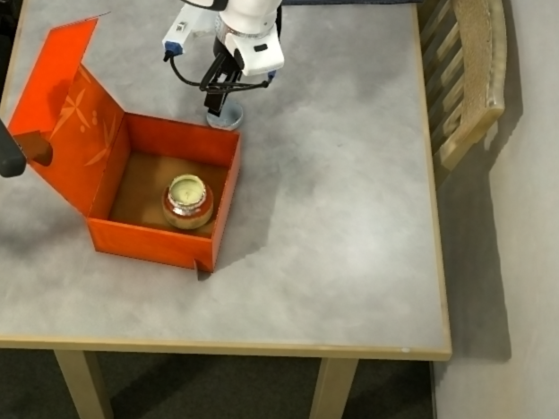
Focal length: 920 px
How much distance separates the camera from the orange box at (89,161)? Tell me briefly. Close to 4.6 ft.
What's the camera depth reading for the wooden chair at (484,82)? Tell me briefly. 5.0 ft, roughly.
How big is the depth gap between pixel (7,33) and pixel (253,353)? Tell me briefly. 1.2 ft more distance.
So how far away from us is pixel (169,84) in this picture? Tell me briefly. About 5.4 ft.
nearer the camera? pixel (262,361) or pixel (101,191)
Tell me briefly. Pixel (101,191) is the nearer one.
